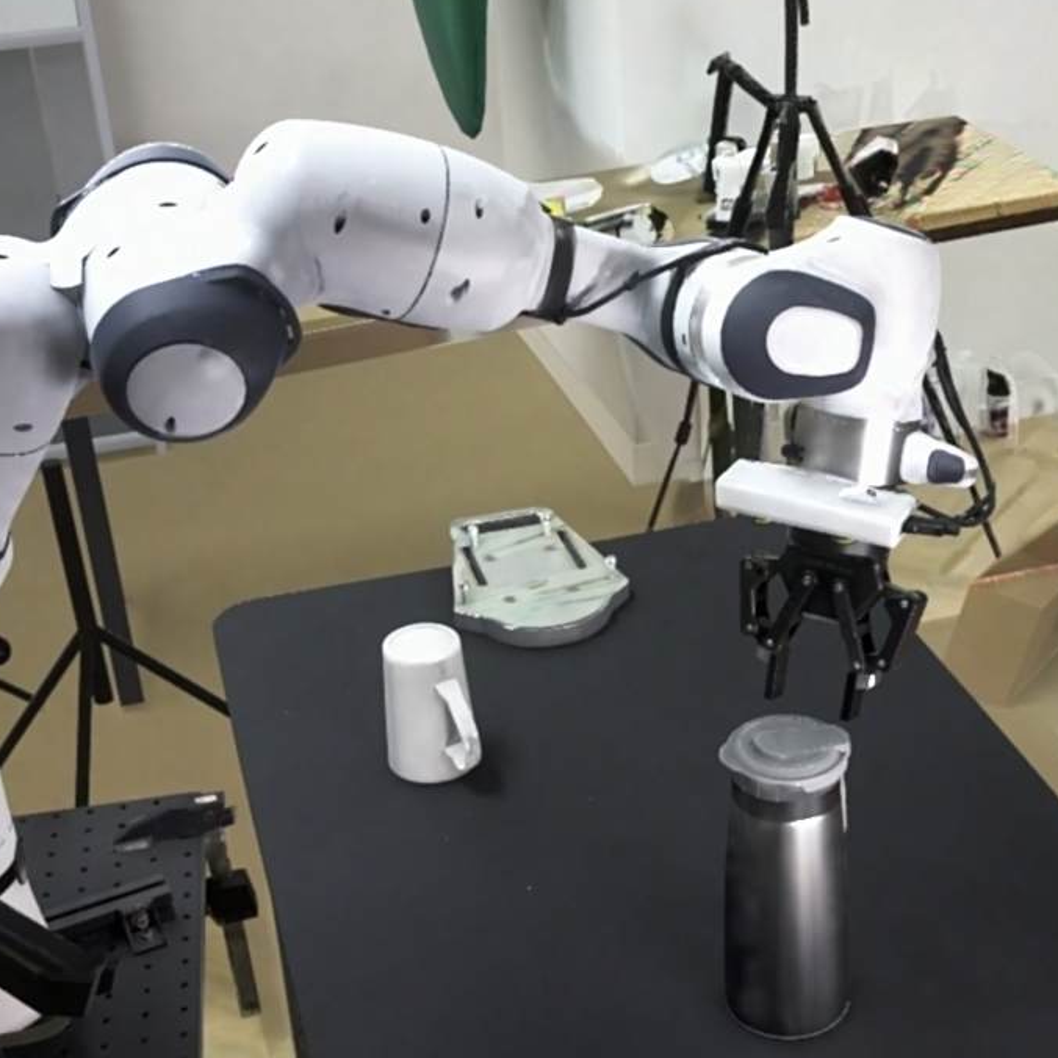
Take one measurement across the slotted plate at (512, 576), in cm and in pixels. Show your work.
Real span ≈ 17.7 cm
Edge pixels: (454, 581), (619, 572)
Span in pixels = √((619 − 454)² + (581 − 572)²) = 165 px
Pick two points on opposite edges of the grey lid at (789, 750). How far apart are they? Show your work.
Real span ≈ 8.8 cm
Edge pixels: (729, 737), (846, 762)
Span in pixels = √((846 − 729)² + (762 − 737)²) = 120 px
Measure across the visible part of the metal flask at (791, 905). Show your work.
Real span ≈ 9.1 cm
Edge pixels: (725, 905), (847, 905)
Span in pixels = 847 − 725 = 122 px
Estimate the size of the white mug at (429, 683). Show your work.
Real span ≈ 14.5 cm
Edge pixels: (426, 624), (436, 782)
Span in pixels = √((436 − 426)² + (782 − 624)²) = 158 px
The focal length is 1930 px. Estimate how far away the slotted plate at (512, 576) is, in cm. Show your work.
Depth = focal length × real span ÷ span in pixels = 1930 × 17.7 ÷ 165 = 207.0 cm
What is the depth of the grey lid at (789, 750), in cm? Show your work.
Depth = focal length × real span ÷ span in pixels = 1930 × 8.8 ÷ 120 = 141.5 cm
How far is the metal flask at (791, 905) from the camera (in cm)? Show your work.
Depth = focal length × real span ÷ span in pixels = 1930 × 9.1 ÷ 122 = 144.0 cm
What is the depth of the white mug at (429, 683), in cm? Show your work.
Depth = focal length × real span ÷ span in pixels = 1930 × 14.5 ÷ 158 = 177.1 cm
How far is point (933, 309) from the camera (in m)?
1.33
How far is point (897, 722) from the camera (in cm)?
183.1
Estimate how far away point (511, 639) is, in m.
1.98
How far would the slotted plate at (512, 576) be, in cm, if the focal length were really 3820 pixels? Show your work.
Depth = focal length × real span ÷ span in pixels = 3820 × 17.7 ÷ 165 = 409.8 cm
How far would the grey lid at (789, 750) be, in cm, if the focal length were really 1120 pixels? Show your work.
Depth = focal length × real span ÷ span in pixels = 1120 × 8.8 ÷ 120 = 82.1 cm
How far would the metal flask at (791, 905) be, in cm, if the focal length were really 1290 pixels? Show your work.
Depth = focal length × real span ÷ span in pixels = 1290 × 9.1 ÷ 122 = 96.2 cm
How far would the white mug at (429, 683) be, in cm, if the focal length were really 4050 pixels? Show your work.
Depth = focal length × real span ÷ span in pixels = 4050 × 14.5 ÷ 158 = 371.7 cm
